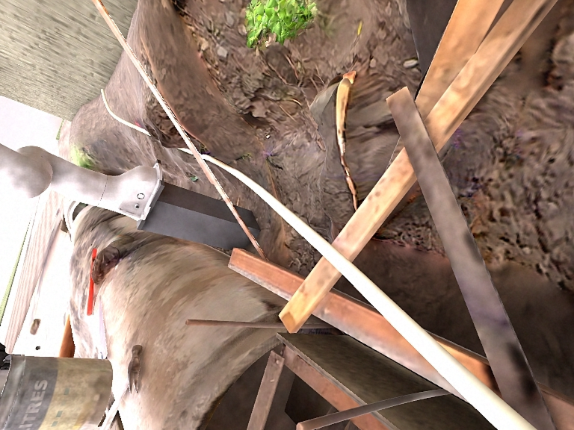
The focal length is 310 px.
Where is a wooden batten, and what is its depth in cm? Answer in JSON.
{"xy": [470, 257], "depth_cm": 35.7}
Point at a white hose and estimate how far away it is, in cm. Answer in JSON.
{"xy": [489, 404], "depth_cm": 26.3}
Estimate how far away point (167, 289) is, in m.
1.125
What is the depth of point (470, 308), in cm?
34.8
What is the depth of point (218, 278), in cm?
111.4
